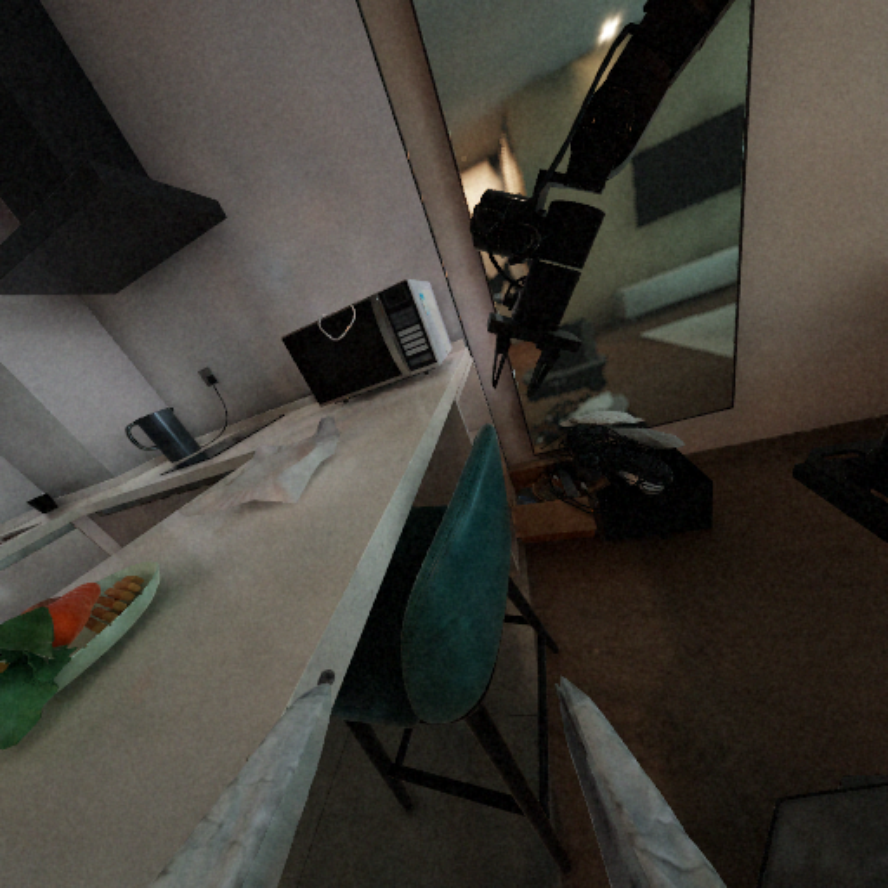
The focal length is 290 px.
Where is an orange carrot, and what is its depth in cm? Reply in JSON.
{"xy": [33, 652], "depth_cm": 22.9}
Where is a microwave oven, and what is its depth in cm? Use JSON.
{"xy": [384, 325], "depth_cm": 87.8}
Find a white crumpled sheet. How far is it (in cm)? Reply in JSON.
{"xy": [283, 463], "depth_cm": 63.3}
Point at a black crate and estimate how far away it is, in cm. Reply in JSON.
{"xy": [644, 503], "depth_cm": 106.0}
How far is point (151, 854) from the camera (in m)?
0.136
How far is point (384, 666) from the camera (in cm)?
41.2
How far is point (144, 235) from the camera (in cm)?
106.8
